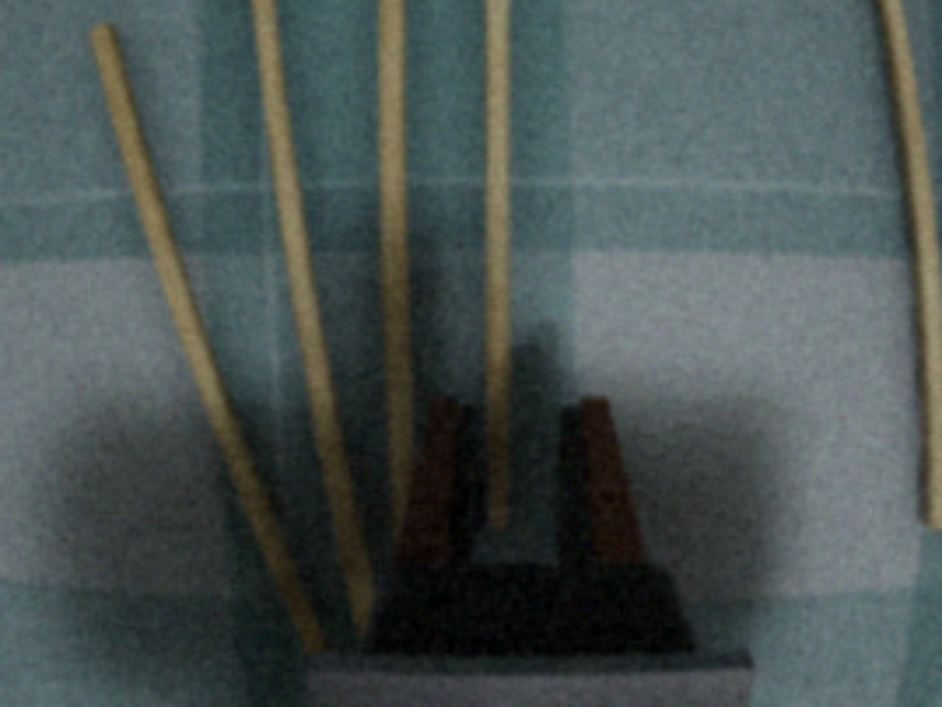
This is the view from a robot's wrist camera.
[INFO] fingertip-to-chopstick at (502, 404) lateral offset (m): left 0.003
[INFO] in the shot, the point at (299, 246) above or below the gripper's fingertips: above
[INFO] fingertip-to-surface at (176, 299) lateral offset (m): left 0.067
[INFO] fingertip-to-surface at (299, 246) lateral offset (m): left 0.042
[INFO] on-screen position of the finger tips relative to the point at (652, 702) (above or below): above
